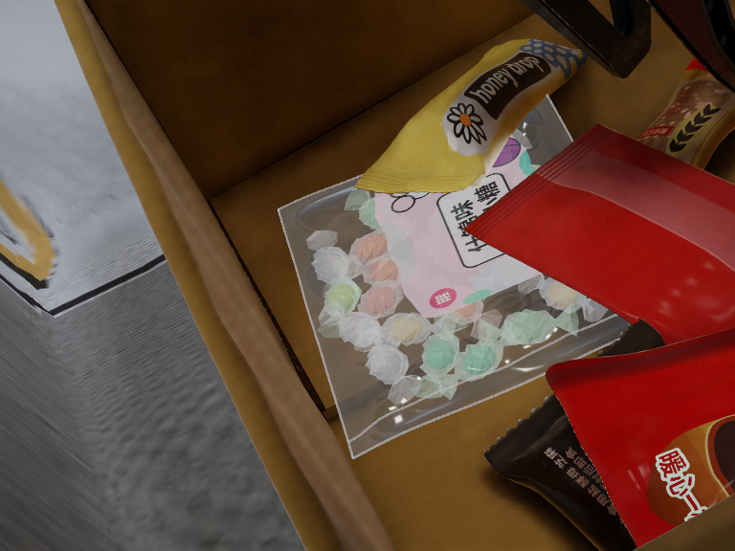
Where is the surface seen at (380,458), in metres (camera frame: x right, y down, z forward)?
(0.003, 0.048, 0.469)

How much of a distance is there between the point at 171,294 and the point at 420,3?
12.6cm

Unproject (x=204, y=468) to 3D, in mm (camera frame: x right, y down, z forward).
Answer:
(-48, 57, 528)

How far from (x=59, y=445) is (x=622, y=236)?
0.183 m

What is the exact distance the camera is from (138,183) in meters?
0.421

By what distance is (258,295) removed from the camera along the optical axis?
1.747 feet

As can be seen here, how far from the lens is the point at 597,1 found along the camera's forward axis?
0.578 metres

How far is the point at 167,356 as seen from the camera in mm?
572

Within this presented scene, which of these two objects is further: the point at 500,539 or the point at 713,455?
the point at 500,539

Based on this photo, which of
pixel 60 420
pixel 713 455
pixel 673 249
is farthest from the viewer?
pixel 60 420

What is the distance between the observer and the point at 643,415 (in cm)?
40.8

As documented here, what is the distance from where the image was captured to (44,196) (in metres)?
0.644

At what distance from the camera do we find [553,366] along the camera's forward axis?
1.392ft

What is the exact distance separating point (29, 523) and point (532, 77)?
0.195 m

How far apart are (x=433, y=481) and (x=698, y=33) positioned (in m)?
0.129

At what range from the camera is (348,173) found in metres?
0.564

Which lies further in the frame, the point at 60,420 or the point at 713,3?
the point at 60,420
